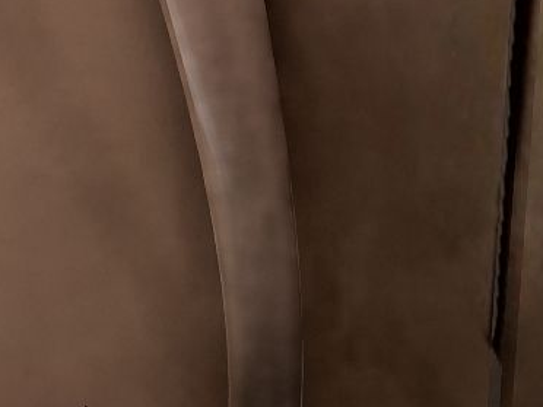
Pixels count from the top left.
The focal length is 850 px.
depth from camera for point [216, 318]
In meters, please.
Roughly 0.149 m from the viewpoint.
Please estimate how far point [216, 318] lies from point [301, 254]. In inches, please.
I'd say 0.8 in.
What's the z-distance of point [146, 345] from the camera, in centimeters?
Depth: 14.4 cm.
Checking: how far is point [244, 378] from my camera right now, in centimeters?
Maybe 12.3 cm.
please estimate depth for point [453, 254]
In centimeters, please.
It's roughly 17.5 cm from the lens.
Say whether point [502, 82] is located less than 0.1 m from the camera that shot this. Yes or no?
no
